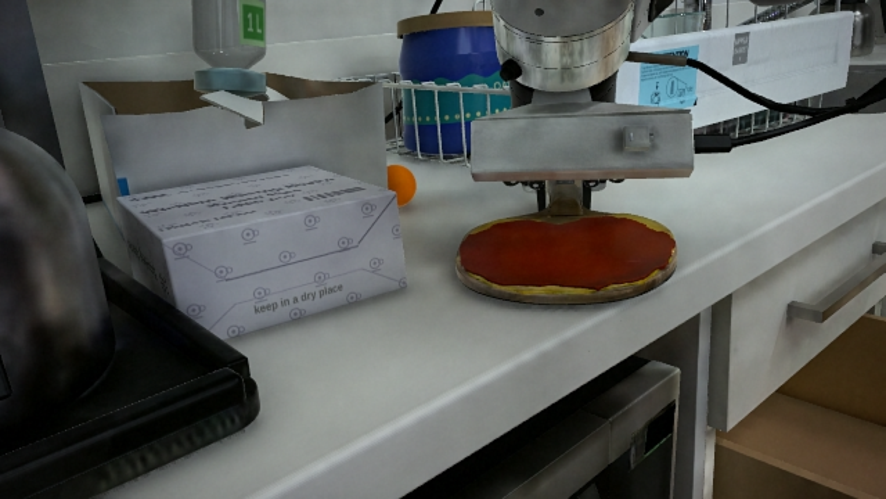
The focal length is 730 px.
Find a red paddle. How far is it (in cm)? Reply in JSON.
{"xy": [541, 270], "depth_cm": 46.1}
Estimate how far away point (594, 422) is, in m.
0.507
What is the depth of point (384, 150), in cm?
60.7
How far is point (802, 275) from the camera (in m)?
0.697
